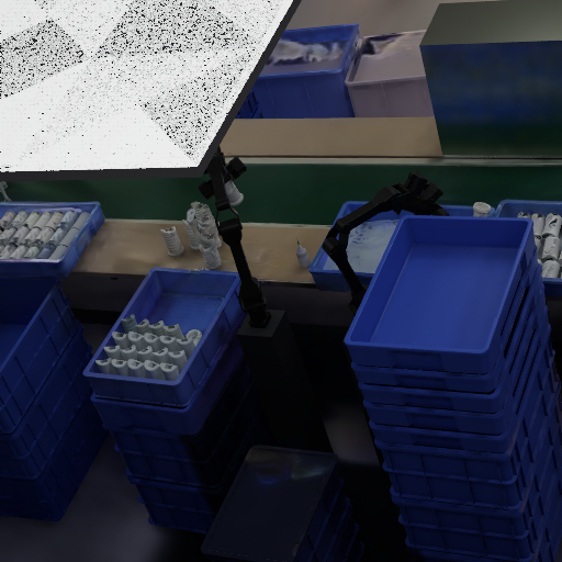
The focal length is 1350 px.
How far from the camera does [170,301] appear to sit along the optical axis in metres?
5.200

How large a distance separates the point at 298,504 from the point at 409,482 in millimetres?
412

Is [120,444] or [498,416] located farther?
[120,444]

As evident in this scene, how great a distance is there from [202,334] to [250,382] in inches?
11.14

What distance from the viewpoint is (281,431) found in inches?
202.05

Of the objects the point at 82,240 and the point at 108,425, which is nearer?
the point at 108,425

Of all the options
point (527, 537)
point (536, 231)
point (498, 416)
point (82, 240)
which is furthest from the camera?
point (82, 240)

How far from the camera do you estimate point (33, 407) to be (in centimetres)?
523.0

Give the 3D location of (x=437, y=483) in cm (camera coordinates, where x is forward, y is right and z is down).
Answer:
(429.8, 49.7, 64.3)

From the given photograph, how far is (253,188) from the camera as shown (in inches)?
218.21

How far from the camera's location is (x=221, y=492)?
495.9 centimetres

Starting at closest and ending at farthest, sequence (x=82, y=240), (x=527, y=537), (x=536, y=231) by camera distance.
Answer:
(x=527, y=537) < (x=536, y=231) < (x=82, y=240)

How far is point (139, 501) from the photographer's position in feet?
17.083

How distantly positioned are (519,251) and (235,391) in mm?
1376

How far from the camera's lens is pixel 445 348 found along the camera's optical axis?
12.692ft

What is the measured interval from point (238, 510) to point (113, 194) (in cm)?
175.9

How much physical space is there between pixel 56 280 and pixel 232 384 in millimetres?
912

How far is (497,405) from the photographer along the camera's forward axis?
3959 mm

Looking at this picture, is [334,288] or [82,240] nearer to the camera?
[334,288]

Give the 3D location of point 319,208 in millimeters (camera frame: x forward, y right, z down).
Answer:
(5316, 153, -287)

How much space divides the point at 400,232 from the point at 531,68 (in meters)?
0.997

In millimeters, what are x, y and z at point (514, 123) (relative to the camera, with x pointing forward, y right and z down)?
(5120, 883, -596)

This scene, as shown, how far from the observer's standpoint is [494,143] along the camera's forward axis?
5213mm
